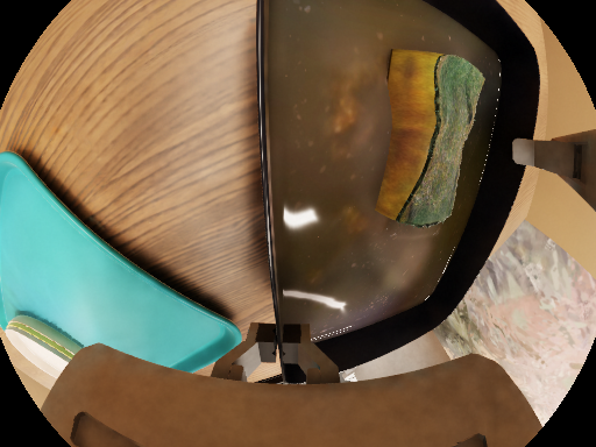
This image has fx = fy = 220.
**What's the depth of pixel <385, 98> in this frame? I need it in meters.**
It's roughly 0.085 m from the lens.

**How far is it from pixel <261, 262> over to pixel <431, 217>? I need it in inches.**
It's about 5.1 in.

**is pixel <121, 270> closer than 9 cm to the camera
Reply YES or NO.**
NO

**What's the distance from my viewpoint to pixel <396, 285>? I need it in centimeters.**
About 17.1 cm.

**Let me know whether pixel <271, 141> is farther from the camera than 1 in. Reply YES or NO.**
YES

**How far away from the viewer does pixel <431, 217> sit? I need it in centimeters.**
Roughly 10.4 cm from the viewpoint.

